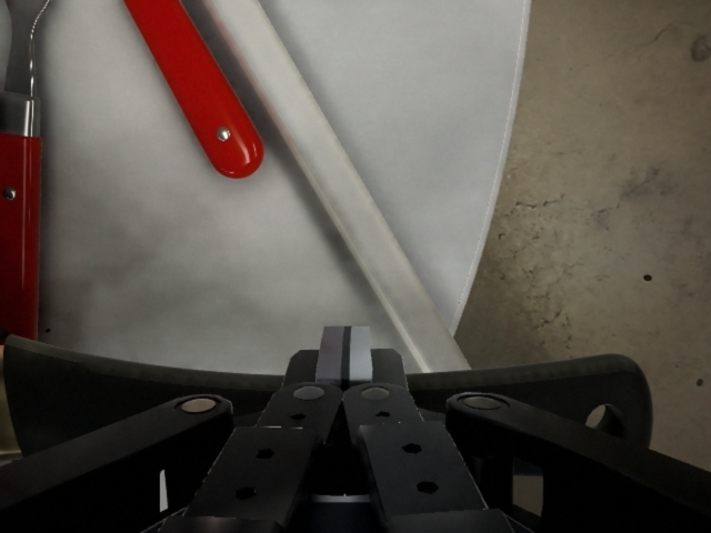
- please estimate depth for the point at (386, 368)
- Approximately 0.143 meters.
- distance from camera to the red handled knife @ (219, 112)?
- Approximately 0.223 meters.
- distance camera the point at (600, 312)
- Approximately 1.023 meters.
- Distance of the point at (154, 26) from camera < 0.1 meters? (yes/no)
- No.
- I need the actual distance from the red handled knife @ (219, 112) to the point at (193, 469), not the on-screen one.
- Approximately 0.144 meters.
- Estimate how far the point at (422, 486) lies from the point at (477, 321) in the physical scene.
- Approximately 0.962 meters.
- Say the depth of the point at (422, 486).
- Approximately 0.082 meters.
